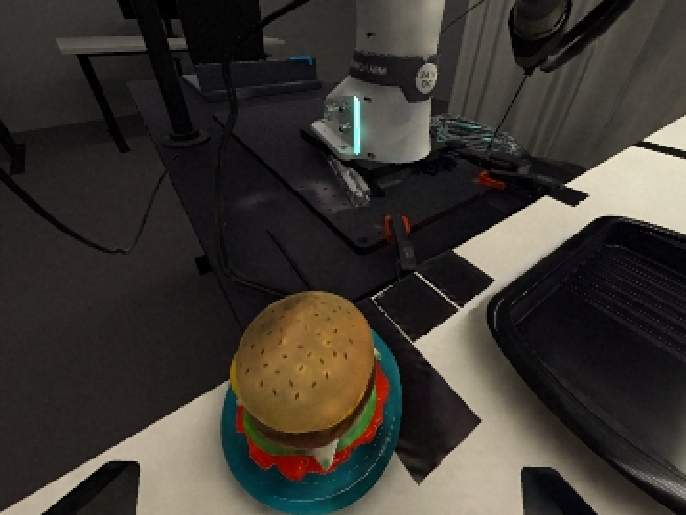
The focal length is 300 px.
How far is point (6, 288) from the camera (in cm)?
120.2
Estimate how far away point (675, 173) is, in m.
0.460
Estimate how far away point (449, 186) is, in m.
0.466
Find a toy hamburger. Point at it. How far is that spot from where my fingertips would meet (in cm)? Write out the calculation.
Where the fingertips would meet: at (332, 469), depth: about 7.9 cm
Toy hamburger: at (297, 387), depth: about 12.0 cm
Ahead = object depth - fingertip depth = 12.0 - 7.9 = 4.1 cm
Right of the fingertips: about -1.8 cm
Down from the fingertips: about 0.2 cm
Total distance = sqrt(ahead^2 + right^2 + down^2) = sqrt(4.1^2 + (-1.8)^2 + 0.2^2) = 4.5 cm
